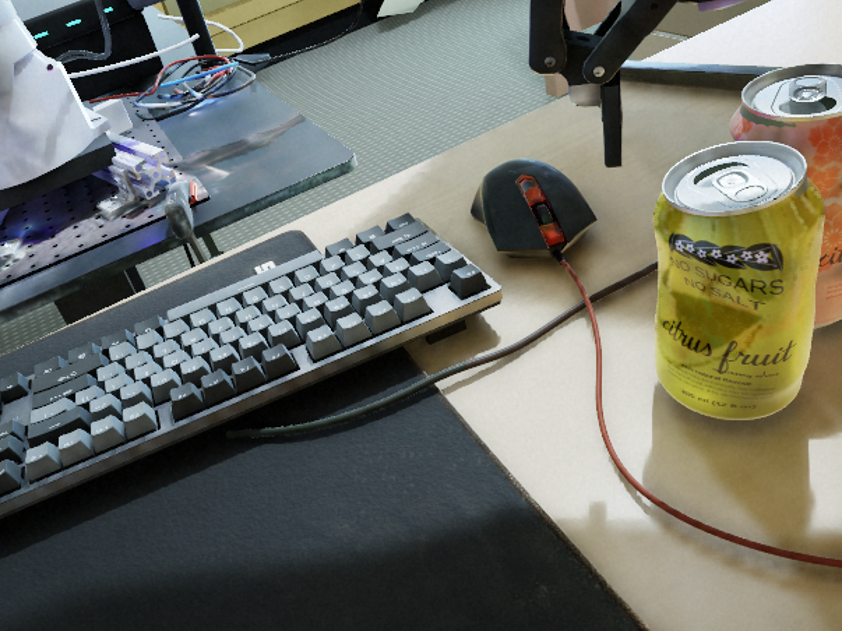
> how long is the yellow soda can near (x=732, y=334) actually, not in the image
Around 126 mm, longest side.
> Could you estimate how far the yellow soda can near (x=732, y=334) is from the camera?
Looks like 331 mm.
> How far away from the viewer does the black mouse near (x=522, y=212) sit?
It's 519 mm away.
